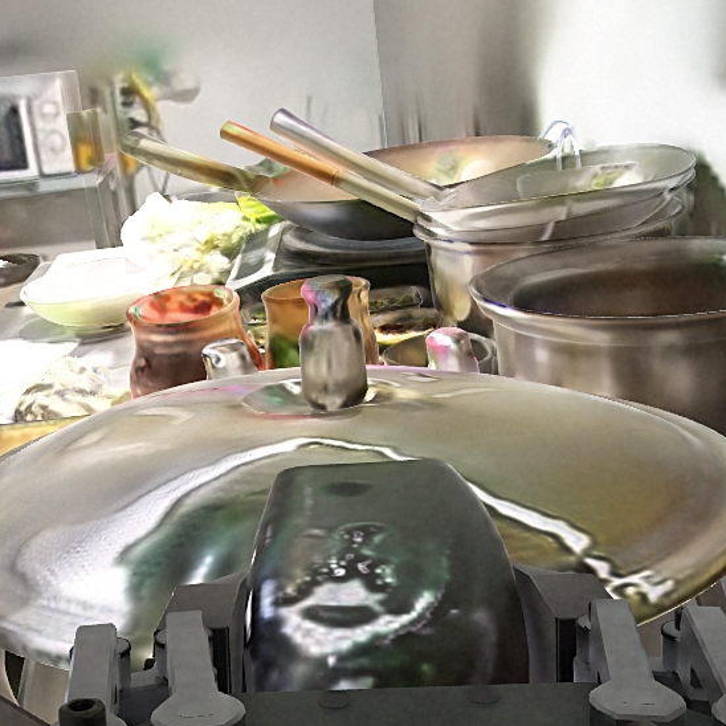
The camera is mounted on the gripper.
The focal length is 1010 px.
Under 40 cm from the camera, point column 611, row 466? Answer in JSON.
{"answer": true}

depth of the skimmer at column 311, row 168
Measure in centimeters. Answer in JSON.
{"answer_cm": 106.9}

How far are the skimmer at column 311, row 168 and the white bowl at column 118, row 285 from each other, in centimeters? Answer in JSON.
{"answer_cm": 47.7}

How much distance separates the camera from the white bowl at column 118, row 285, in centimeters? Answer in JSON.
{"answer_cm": 143.2}

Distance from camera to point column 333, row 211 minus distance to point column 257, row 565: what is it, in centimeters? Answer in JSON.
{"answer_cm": 97.1}

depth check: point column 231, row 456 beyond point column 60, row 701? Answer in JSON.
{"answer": false}

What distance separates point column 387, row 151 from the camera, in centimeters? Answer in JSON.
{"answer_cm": 149.4}

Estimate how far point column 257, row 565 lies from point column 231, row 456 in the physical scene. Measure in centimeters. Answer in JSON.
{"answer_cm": 9.1}

